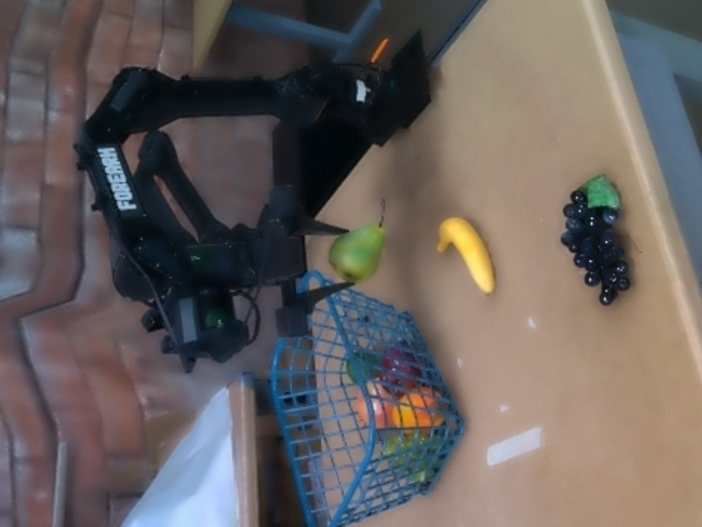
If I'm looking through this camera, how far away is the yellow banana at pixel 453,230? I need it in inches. 41.7 inches
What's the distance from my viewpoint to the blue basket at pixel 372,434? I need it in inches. 36.6 inches
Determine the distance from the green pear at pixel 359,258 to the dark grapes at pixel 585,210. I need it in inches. 11.5 inches
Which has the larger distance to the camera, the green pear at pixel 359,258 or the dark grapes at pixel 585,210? The green pear
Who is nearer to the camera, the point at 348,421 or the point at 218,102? The point at 218,102
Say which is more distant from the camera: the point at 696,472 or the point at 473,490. The point at 473,490
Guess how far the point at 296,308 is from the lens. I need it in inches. 36.4 inches
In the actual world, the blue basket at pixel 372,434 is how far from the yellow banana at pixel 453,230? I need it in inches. 12.1 inches
